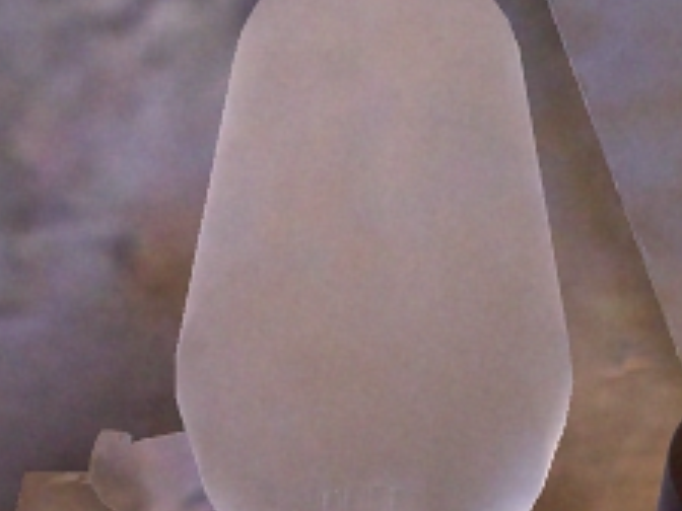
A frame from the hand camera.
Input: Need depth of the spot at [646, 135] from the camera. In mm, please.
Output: 178
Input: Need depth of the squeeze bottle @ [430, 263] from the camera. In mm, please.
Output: 117
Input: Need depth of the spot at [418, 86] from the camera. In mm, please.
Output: 138
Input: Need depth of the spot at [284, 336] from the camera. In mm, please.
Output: 114
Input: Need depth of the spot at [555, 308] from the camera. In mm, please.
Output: 125
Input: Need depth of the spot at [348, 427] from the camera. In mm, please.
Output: 111
